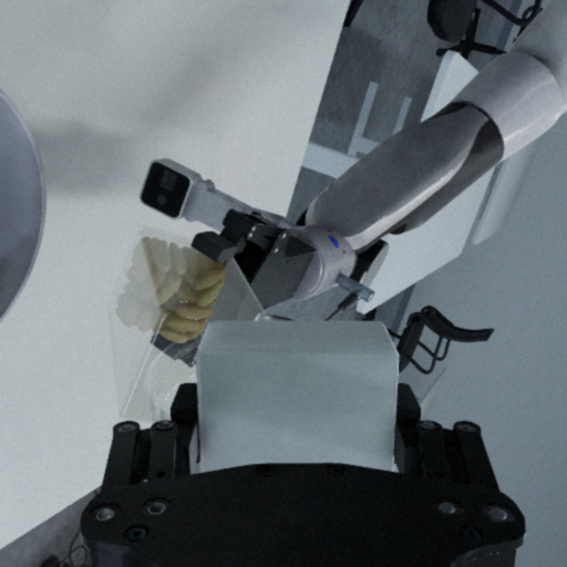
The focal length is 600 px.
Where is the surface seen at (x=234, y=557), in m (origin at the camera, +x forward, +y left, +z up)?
(0.109, 0.009, -0.050)

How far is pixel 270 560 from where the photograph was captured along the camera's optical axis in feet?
0.355

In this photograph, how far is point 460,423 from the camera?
165 millimetres

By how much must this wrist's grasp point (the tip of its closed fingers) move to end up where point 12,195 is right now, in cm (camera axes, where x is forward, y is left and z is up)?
(20.7, 18.3, 9.9)

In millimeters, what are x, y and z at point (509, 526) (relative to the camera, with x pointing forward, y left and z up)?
(117, -45, -48)

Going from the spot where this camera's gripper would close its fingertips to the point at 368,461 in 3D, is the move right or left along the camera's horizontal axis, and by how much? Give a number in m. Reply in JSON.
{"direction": "right", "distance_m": 0.021}

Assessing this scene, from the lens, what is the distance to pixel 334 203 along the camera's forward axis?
521 mm

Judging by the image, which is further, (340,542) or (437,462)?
(437,462)

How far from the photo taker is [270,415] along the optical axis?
0.171 m

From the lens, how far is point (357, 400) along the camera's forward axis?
170mm

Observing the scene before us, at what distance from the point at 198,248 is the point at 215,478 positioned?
0.198m

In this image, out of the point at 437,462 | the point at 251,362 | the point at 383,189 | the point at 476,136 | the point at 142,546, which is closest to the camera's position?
the point at 142,546

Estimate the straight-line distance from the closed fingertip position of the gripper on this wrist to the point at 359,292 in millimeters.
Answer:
287

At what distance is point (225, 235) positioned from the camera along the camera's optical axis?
1.103 feet

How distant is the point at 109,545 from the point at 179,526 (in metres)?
0.014

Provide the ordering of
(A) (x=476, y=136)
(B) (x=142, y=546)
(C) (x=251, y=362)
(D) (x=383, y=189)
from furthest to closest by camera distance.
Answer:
(A) (x=476, y=136)
(D) (x=383, y=189)
(C) (x=251, y=362)
(B) (x=142, y=546)

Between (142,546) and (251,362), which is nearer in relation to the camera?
(142,546)

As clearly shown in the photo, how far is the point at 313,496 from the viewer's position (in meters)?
0.127

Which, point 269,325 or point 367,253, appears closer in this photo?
point 269,325

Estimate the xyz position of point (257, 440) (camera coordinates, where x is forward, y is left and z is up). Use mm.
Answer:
(173, 8, -45)

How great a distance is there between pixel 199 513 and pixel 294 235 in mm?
348

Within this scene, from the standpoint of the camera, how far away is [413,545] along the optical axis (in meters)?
0.112

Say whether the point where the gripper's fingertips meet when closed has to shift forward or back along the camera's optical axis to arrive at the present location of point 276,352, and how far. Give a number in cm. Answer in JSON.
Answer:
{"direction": "back", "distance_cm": 2.2}

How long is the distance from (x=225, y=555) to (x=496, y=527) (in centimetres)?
5.3

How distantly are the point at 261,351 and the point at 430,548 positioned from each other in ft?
0.234

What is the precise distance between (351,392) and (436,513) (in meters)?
0.052

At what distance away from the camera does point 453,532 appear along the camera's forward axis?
0.380ft
